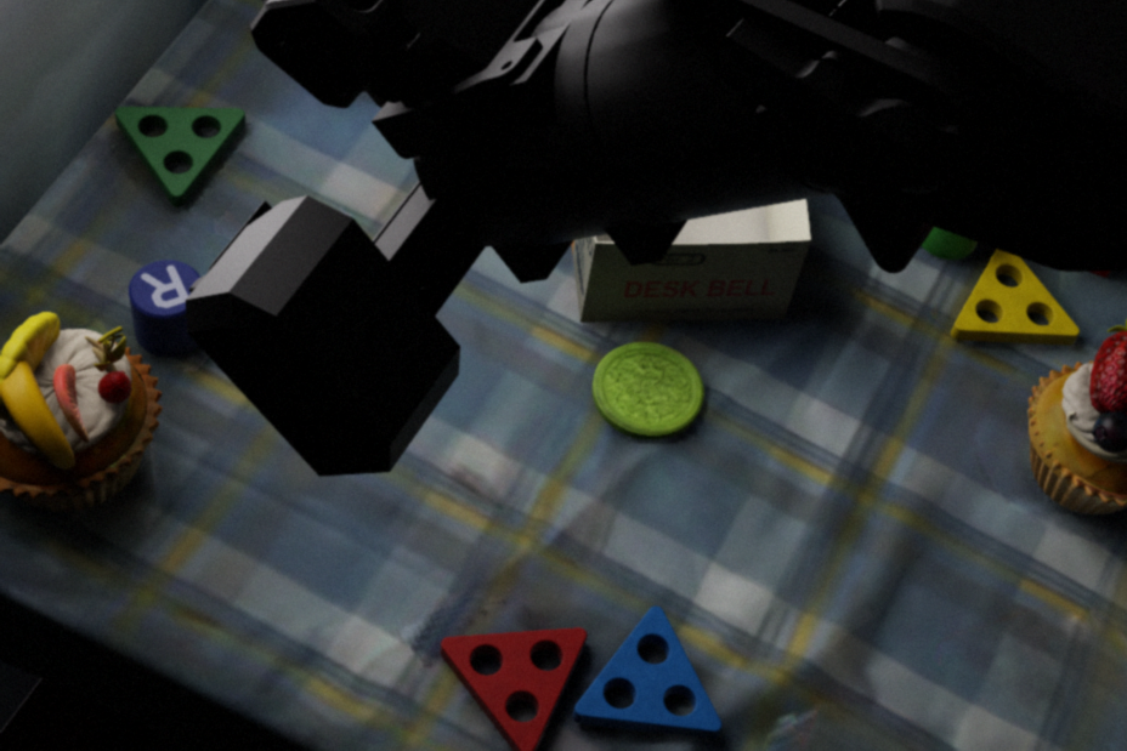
How wide is the light green round cookie from the gripper's point of view?
(A) 9.4 cm
(B) 4.5 cm
Answer:
(B) 4.5 cm
the depth at the blue triangle located at [645, 682]?
(A) 29.3 cm
(B) 115.6 cm
(C) 46.3 cm
(D) 73.2 cm
Answer:
(D) 73.2 cm
Tell me the distance from the camera to the red triangle located at [534, 686].
(A) 46.9 cm
(B) 72.5 cm
Answer:
(B) 72.5 cm
